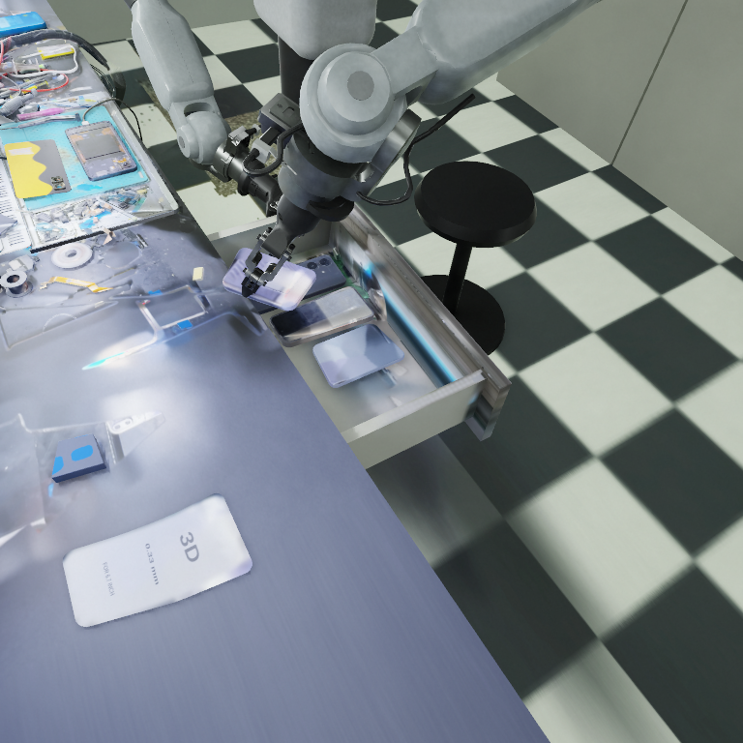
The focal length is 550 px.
Question: The turquoise mat at <59, 136> is how far from the camera?
Answer: 0.947 m.

Question: How long is the dark phone at <315, 312> please?
Answer: 0.164 m.

Question: Quick one: the dark phone at <315, 312> or the white card at <187, 551>, which is farther out from the camera?
Answer: The dark phone.

